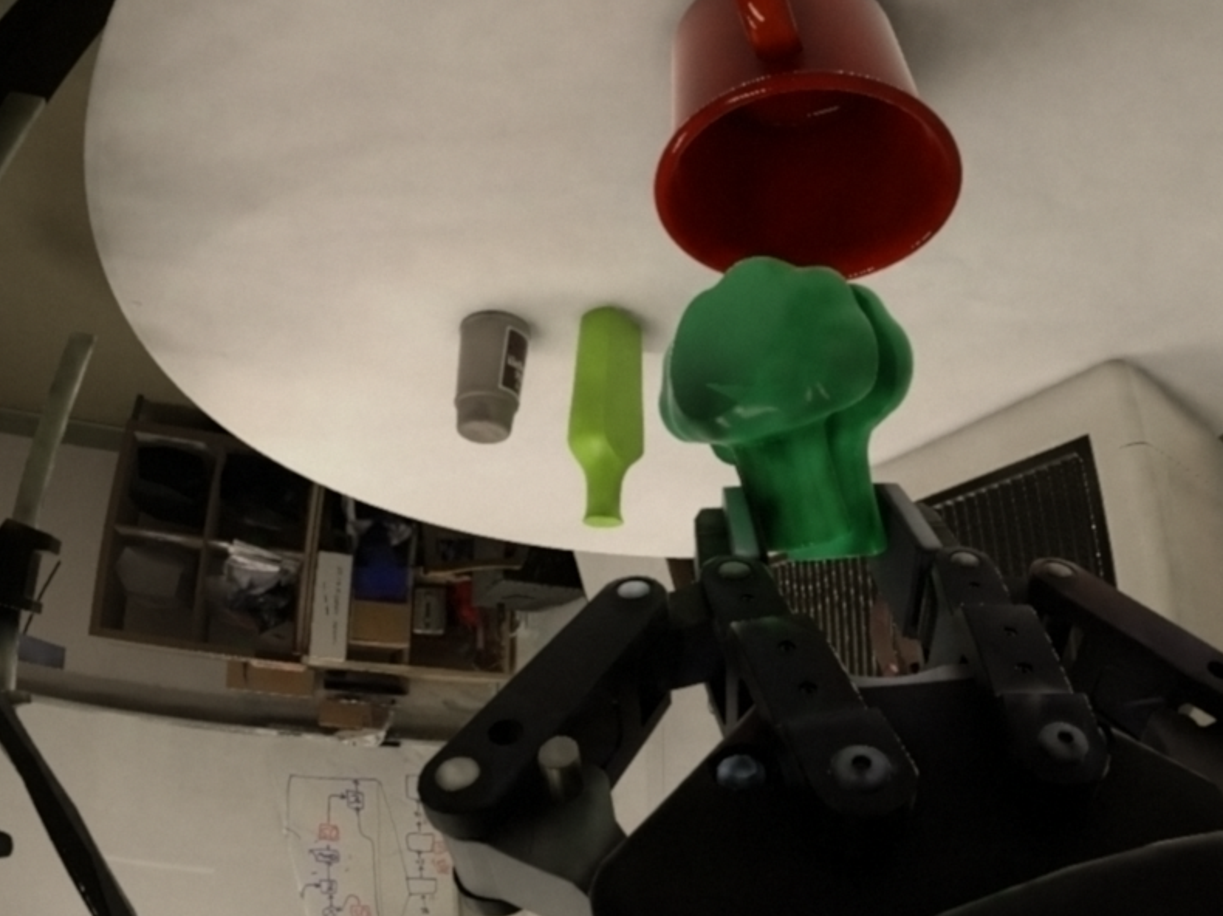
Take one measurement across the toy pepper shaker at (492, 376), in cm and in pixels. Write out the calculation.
Physical size ≈ 3.8 cm
Edge pixels: (456, 374), (523, 379)
Size in the image = √((523 − 456)² + (379 − 374)²) = 67 px
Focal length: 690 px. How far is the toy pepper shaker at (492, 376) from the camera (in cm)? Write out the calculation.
Depth = focal length × physical size / size in the image = 690 × 3.8 / 67 = 39.1 cm
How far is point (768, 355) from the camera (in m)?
0.134
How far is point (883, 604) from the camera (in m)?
0.564
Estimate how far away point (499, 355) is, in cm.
36.9
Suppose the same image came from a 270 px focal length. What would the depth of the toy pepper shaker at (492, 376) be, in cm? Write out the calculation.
Depth = focal length × physical size / size in the image = 270 × 3.8 / 67 = 15.3 cm
